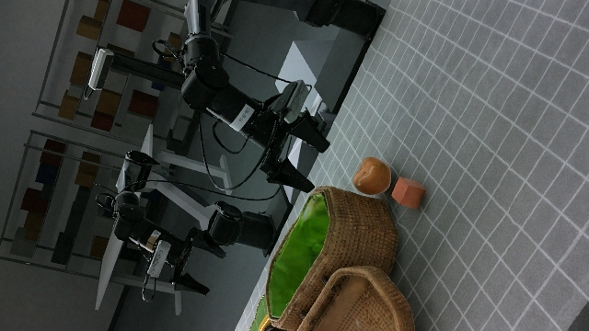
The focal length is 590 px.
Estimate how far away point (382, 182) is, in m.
0.998
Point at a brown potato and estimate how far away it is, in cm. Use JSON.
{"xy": [371, 175], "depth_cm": 100.1}
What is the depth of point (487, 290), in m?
0.746
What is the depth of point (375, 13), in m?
1.283
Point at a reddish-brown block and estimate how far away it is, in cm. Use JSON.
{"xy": [415, 194], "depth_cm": 93.0}
